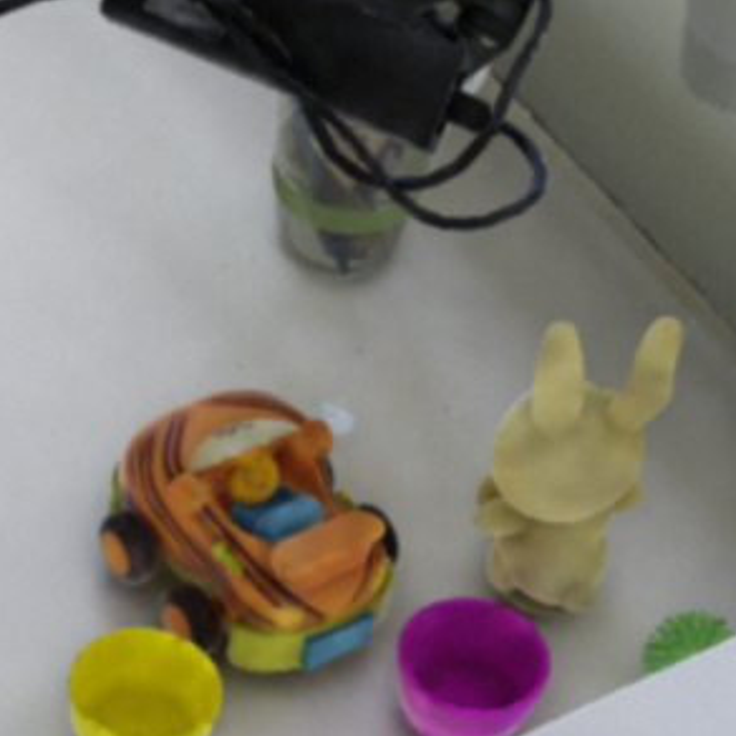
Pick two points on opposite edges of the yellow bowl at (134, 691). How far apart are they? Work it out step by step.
Actual span ≈ 6.1 cm
Opposite edges: (71, 713), (221, 693)
Span in the image = √((221 − 71)² + (713 − 693)²) = 151 px
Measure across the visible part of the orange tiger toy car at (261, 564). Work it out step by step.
Actual span ≈ 11.8 cm
Opposite edges: (165, 413), (324, 662)
Span in the image = √((324 − 165)² + (662 − 413)²) = 295 px
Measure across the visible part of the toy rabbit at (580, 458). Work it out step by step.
Actual span ≈ 5.8 cm
Opposite edges: (496, 431), (637, 476)
Span in the image = √((637 − 496)² + (476 − 431)²) = 148 px
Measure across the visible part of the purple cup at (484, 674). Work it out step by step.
Actual span ≈ 5.9 cm
Opposite edges: (396, 674), (548, 674)
Span in the image = 548 − 396 = 152 px
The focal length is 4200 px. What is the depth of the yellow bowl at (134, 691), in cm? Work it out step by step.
Distance from the camera = focal length × actual span ÷ span in the image = 4200 × 6.1 ÷ 151 = 169.7 cm
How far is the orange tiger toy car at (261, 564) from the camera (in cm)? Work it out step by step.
Distance from the camera = focal length × actual span ÷ span in the image = 4200 × 11.8 ÷ 295 = 168.0 cm
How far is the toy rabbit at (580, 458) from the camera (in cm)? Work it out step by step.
Distance from the camera = focal length × actual span ÷ span in the image = 4200 × 5.8 ÷ 148 = 164.6 cm
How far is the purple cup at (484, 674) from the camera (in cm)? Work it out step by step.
Distance from the camera = focal length × actual span ÷ span in the image = 4200 × 5.9 ÷ 152 = 163.0 cm
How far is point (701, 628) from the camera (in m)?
1.63
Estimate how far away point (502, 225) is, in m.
1.81
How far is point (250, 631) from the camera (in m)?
1.62
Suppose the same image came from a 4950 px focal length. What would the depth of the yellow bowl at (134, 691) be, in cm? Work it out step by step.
Distance from the camera = focal length × actual span ÷ span in the image = 4950 × 6.1 ÷ 151 = 200.0 cm
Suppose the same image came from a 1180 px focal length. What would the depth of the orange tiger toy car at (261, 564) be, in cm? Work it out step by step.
Distance from the camera = focal length × actual span ÷ span in the image = 1180 × 11.8 ÷ 295 = 47.2 cm
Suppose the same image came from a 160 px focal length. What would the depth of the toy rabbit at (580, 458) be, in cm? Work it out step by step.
Distance from the camera = focal length × actual span ÷ span in the image = 160 × 5.8 ÷ 148 = 6.3 cm
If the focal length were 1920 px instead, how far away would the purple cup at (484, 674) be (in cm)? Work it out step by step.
Distance from the camera = focal length × actual span ÷ span in the image = 1920 × 5.9 ÷ 152 = 74.5 cm
